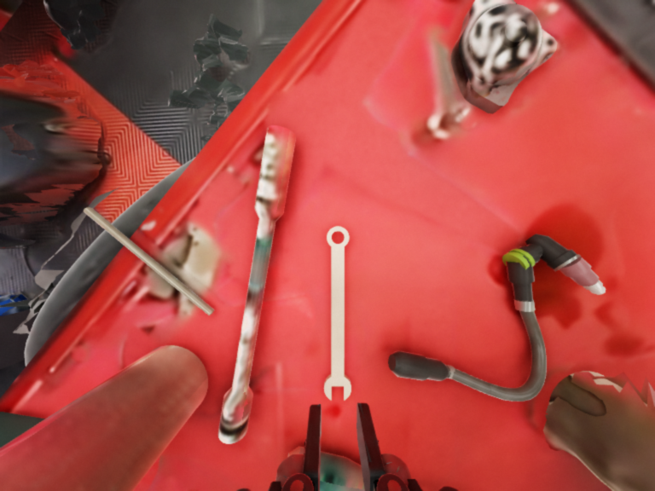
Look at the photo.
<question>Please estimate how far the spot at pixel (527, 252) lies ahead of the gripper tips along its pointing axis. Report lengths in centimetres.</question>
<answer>Around 4.4 centimetres.</answer>
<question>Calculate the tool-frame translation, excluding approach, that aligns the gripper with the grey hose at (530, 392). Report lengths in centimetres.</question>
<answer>Right 15.2 centimetres, then down 1.4 centimetres.</answer>
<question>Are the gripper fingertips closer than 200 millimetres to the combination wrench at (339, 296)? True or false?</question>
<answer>True.</answer>
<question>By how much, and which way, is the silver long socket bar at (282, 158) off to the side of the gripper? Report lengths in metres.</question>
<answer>Left 0.041 metres.</answer>
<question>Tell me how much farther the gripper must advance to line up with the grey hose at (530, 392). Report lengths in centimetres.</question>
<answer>Around 3.9 centimetres.</answer>
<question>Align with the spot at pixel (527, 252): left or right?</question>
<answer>Right.</answer>
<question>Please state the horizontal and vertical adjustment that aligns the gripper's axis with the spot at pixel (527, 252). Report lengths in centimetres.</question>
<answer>Right 15.0 centimetres, then up 9.6 centimetres.</answer>
